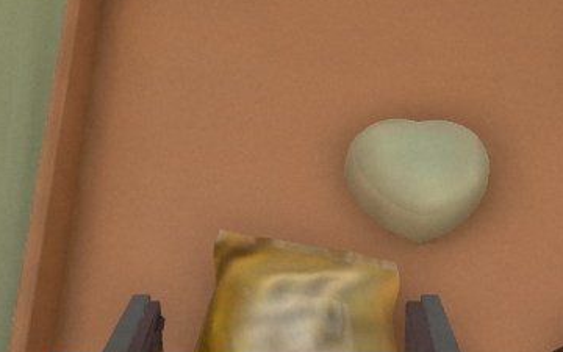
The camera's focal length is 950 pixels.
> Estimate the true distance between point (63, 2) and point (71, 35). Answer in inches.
1.3 inches
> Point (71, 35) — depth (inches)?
9.2 inches
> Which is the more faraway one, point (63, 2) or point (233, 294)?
point (63, 2)
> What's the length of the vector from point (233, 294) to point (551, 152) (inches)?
3.7 inches
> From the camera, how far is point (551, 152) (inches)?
9.1 inches
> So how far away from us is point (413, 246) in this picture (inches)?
8.7 inches
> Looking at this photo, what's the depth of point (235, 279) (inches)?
7.3 inches
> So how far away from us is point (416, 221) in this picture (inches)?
8.4 inches
